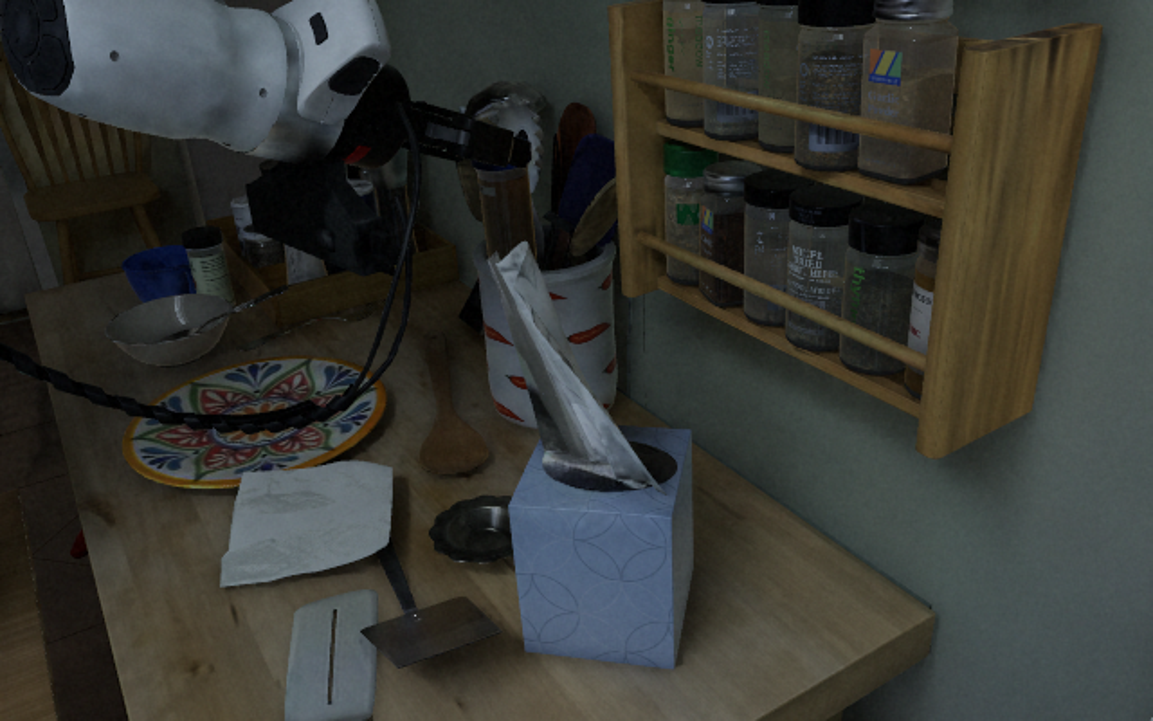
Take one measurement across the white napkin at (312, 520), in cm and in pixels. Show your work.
Actual size ≈ 14.2 cm
Endpoints: (230, 530), (390, 511)
Size in the image = sqrt((390 - 230)^2 + (530 - 511)^2) = 161 px
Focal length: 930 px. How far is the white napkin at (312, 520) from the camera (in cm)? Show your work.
Depth = focal length * actual size / size in the image = 930 * 14.2 / 161 = 82.0 cm
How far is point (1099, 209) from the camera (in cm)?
51.4
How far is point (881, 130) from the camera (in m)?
0.512
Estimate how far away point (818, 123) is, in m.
0.550
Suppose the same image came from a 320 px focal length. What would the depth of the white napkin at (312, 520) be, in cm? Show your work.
Depth = focal length * actual size / size in the image = 320 * 14.2 / 161 = 28.2 cm
